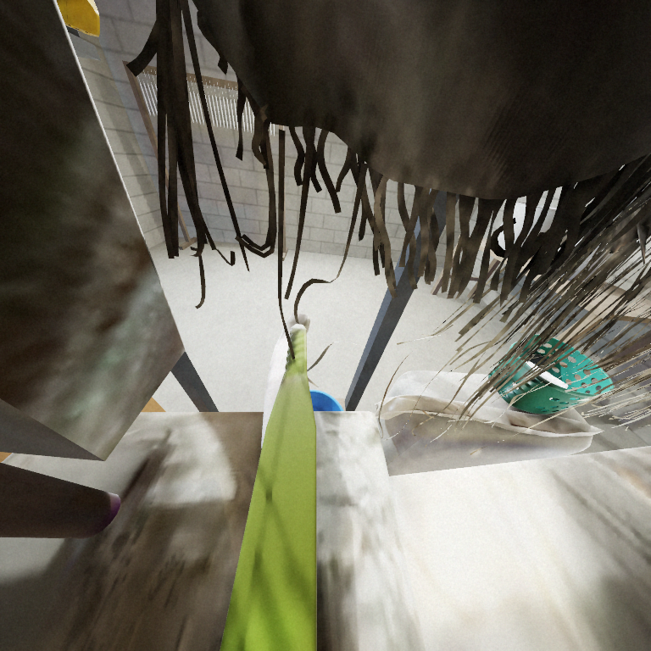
[request] What's the camera's distance to the long green strip at <280, 592>? Reply in plain English.
[reply] Its depth is about 5.5 centimetres.
[request] Looking at this photo, what's the depth of the surface at <169, 122>? Reply in plain English.
[reply] About 5.3 centimetres from the camera.
[request] the surface at <297, 345> further than 30 centimetres from cam
Reply YES or NO.
[reply] NO.
[request] How far away from the viewer does the surface at <392, 269> sit? Reply in plain English.
[reply] Around 6.7 centimetres.
[request] What's the depth of the surface at <264, 505> in this frame? Reply in plain English.
[reply] About 6.7 centimetres from the camera.
[request] Please give distance of the long green strip at <280, 592> from the surface at <413, 442>. Reply in plain English.
[reply] Close to 47.6 centimetres.
[request] Can you estimate how far the surface at <297, 345> is from the surface at <169, 122>? Reply in plain English.
[reply] Roughly 10.0 centimetres in a straight line.
